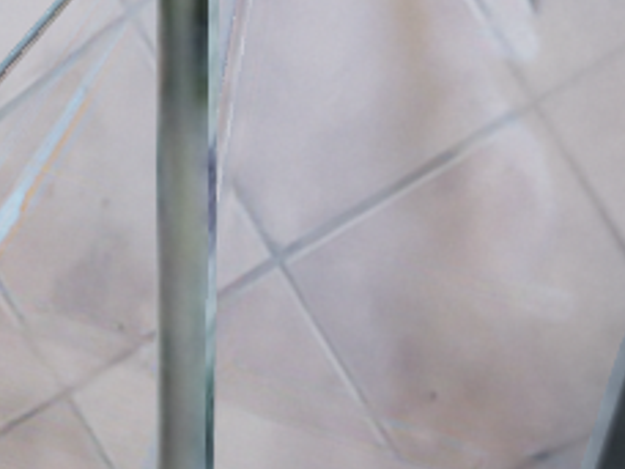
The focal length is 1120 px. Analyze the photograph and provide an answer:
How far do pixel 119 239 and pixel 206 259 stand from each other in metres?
1.105

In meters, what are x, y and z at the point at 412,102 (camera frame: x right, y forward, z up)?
(0.097, 1.144, 0.130)

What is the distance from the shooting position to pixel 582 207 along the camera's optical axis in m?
1.121

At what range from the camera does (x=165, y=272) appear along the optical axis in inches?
5.82

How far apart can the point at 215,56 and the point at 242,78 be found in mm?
1045

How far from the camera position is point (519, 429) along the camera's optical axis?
1.161m

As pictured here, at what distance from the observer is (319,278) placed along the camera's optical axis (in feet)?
3.900

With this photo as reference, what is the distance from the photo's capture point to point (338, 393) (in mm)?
1200

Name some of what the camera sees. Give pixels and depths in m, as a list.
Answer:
- long metal rod [190,138]: 0.145 m

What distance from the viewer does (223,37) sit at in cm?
117.9

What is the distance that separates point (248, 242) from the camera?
1.202 m

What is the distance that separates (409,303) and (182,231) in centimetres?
103.3

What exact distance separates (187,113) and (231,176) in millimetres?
1055

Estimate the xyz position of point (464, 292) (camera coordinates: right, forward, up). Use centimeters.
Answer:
(15.1, 115.6, -5.8)

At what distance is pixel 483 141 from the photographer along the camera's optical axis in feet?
3.719
